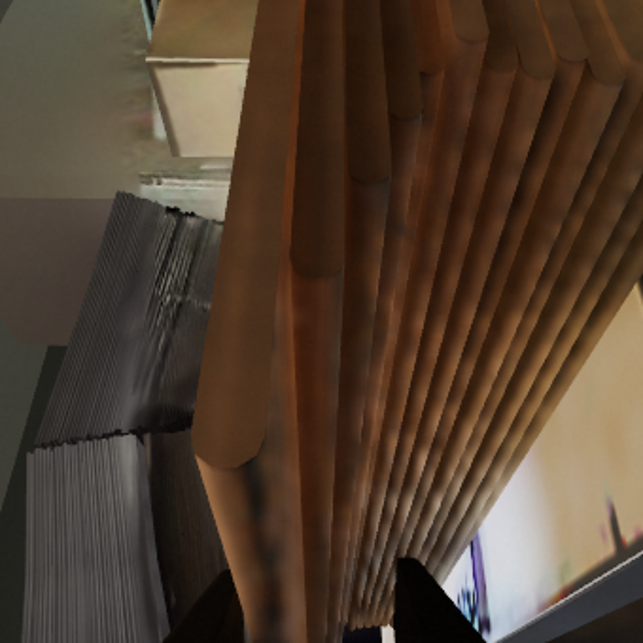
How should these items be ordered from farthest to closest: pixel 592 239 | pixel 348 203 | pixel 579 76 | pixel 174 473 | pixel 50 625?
pixel 174 473 > pixel 50 625 > pixel 592 239 > pixel 579 76 > pixel 348 203

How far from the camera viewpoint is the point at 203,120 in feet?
3.551

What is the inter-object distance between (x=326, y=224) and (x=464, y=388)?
13.8 centimetres

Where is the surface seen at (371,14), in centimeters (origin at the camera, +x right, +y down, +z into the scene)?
(0.7, -4.6, 9.8)

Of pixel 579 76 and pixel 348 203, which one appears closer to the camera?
pixel 348 203

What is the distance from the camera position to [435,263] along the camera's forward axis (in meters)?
0.146

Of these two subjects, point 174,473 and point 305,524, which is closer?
point 305,524

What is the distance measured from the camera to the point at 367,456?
7.18 inches

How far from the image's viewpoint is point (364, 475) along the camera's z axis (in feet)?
0.631

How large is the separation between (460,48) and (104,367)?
0.995 metres

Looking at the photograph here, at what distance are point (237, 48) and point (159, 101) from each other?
0.153m

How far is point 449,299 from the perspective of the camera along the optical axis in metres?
0.156

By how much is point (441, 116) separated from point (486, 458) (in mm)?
145

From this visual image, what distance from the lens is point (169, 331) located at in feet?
3.563

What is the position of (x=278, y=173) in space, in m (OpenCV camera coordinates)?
(-0.004, -0.014, 0.063)

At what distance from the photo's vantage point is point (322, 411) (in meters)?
0.080

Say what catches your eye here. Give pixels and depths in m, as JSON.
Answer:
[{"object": "flat brown carton", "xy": [320, 303], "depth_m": 0.063}]

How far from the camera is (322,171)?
0.070 meters
